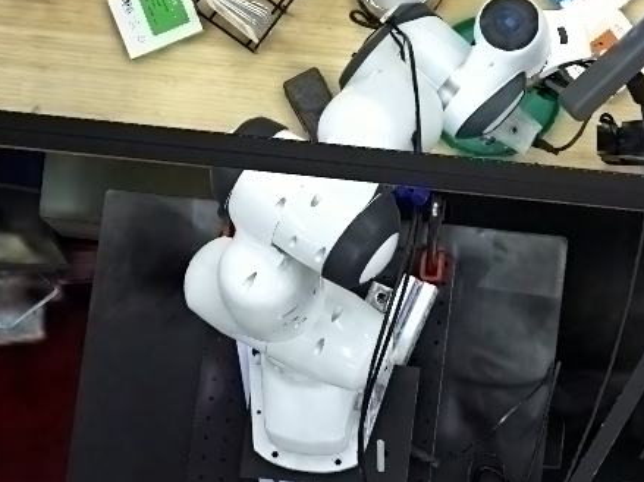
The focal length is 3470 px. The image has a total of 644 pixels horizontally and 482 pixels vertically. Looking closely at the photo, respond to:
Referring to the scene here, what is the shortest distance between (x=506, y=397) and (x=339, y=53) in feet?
1.596

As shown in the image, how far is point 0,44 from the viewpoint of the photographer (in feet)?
14.629

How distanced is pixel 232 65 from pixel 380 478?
0.563 m

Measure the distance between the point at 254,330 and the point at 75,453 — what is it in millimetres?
663

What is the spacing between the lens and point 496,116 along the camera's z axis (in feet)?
13.139

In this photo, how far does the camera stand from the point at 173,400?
173.95 inches

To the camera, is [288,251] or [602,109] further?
[602,109]

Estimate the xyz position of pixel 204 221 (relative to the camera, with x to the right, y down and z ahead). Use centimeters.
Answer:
(-15.0, -2.4, 445.2)

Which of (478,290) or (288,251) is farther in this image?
(478,290)

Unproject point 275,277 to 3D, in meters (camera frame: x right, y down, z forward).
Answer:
(-0.050, 0.039, 3.722)

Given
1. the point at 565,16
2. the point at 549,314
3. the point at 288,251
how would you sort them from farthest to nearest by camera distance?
the point at 549,314 > the point at 565,16 > the point at 288,251

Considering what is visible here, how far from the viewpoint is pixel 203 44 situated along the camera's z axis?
14.546ft

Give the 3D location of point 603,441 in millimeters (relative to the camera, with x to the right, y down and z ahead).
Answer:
(321, 229, 3953)

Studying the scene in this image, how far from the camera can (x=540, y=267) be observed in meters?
4.394

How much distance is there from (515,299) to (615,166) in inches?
8.32

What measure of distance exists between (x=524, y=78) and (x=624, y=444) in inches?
46.16

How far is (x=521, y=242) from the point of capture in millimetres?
4402

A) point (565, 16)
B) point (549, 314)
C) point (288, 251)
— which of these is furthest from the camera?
point (549, 314)

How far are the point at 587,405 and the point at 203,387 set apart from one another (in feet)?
2.836

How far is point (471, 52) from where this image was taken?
398.4cm

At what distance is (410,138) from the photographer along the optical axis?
3.731 meters

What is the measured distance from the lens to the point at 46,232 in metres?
5.089
